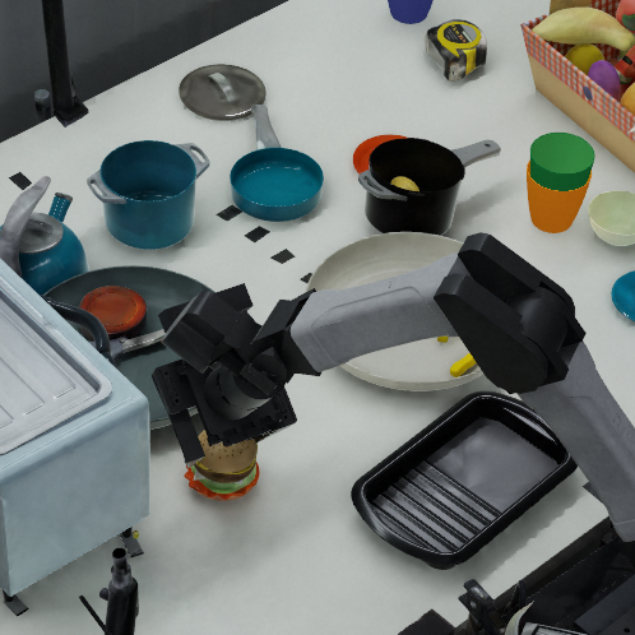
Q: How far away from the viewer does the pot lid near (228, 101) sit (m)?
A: 2.81 metres
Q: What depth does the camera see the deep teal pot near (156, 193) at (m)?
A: 2.68 metres
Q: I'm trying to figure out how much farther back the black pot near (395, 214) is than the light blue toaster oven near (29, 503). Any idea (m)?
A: 0.47 metres
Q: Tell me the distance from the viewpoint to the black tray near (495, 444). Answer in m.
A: 2.41 metres
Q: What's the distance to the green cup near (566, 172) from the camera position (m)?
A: 2.66 metres
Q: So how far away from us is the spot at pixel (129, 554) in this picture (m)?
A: 2.28 metres
